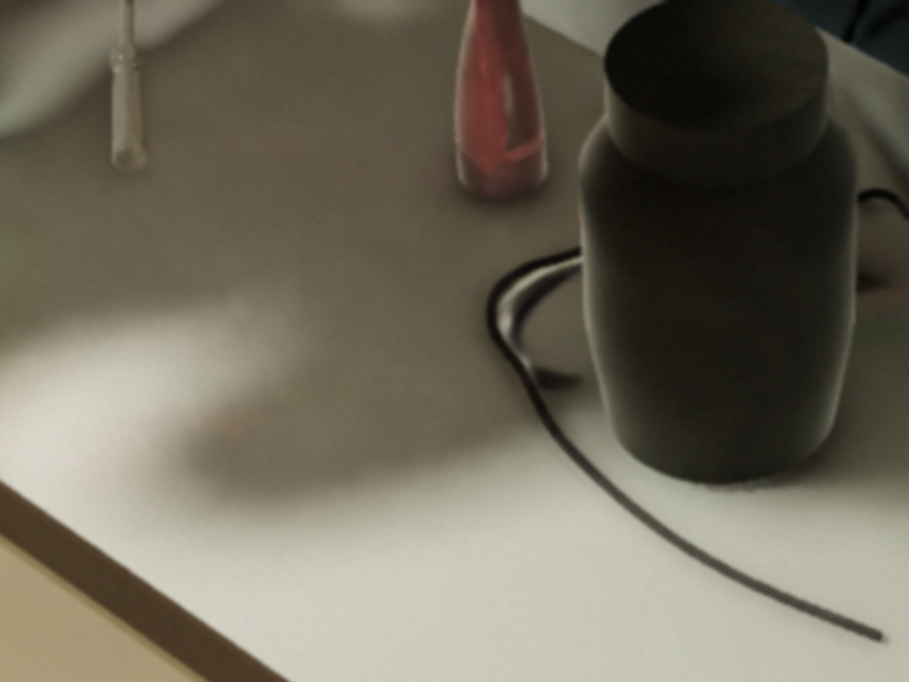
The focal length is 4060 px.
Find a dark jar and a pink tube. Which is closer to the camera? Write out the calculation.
Dark jar: pixel (764, 341), depth ~ 151.1 cm
Pink tube: pixel (495, 90), depth ~ 166.2 cm
Compare the depths: 151.1 < 166.2
Closer to the camera: dark jar
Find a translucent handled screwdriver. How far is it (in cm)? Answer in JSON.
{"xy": [130, 123], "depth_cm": 173.5}
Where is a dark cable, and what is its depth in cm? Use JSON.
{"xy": [814, 612], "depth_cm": 151.5}
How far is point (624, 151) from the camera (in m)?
1.486
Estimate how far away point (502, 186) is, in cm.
170.1
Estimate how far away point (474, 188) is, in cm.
170.7
